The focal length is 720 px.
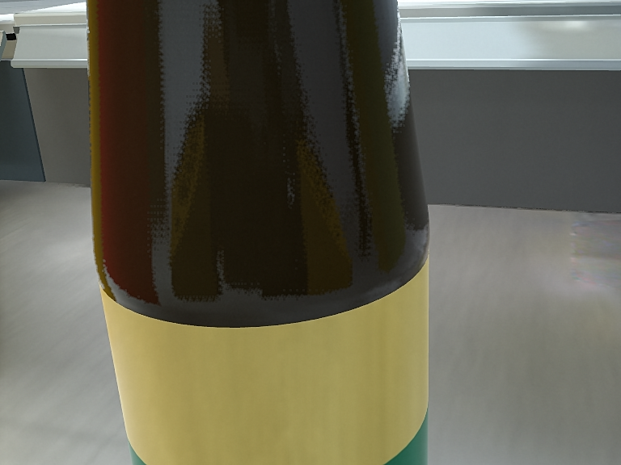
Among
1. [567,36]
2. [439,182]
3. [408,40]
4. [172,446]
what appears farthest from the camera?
[439,182]

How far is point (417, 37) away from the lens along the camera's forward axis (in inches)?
16.68

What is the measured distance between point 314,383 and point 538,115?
0.354 metres

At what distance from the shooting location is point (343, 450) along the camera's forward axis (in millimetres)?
120

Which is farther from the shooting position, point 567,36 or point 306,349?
point 567,36

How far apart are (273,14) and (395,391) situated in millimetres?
66

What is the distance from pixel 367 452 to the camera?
0.405 ft

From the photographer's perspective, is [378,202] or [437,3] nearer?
[378,202]

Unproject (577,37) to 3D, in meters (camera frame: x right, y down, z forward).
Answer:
(0.148, -0.108, 0.397)

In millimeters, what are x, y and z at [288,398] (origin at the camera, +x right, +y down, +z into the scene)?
(-4, 26, 114)

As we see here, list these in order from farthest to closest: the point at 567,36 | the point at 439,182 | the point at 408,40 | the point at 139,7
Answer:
the point at 439,182, the point at 408,40, the point at 567,36, the point at 139,7

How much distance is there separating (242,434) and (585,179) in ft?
1.208

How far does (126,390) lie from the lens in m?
0.128

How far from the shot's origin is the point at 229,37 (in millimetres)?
98

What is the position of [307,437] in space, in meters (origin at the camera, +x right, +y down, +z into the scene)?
(0.000, 0.034, 0.117)

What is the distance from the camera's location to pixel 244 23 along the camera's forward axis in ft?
0.320

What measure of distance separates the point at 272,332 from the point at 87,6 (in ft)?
0.190

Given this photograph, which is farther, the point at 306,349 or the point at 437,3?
the point at 437,3

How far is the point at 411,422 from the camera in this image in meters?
0.131

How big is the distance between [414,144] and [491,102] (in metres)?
0.332

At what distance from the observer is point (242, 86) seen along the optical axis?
0.099 m

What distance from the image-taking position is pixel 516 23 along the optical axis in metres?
0.409
